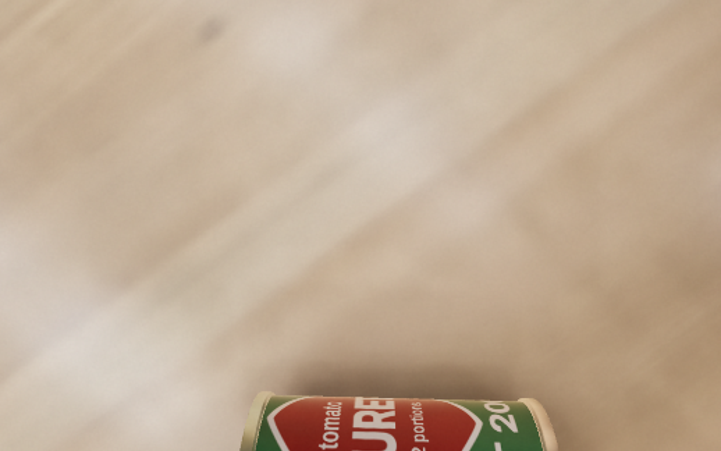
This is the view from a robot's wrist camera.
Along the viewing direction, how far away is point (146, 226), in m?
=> 0.202 m
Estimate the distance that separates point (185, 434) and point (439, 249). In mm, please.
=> 99 mm
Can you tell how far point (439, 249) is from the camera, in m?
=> 0.201 m
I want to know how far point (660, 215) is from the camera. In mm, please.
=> 198 mm
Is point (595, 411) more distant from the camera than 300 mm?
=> no
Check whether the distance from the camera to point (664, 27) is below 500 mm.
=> yes
